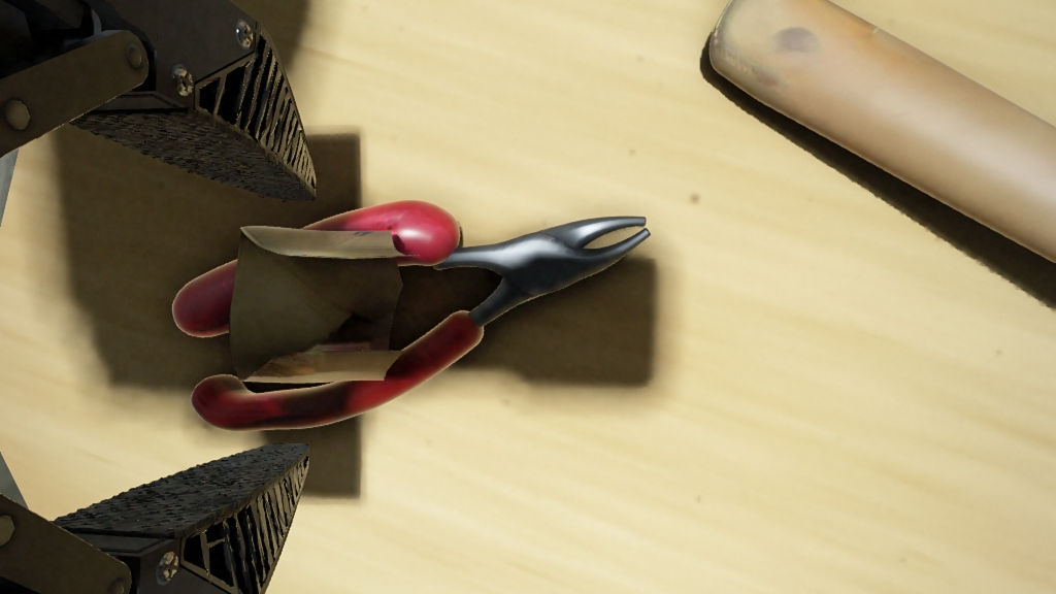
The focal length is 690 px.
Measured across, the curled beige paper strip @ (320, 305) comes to 5.3 cm.
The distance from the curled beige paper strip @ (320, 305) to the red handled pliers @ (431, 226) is 4.3 cm.
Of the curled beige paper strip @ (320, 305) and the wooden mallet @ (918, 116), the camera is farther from the curled beige paper strip.
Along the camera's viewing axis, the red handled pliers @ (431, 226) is 21.2 cm out.
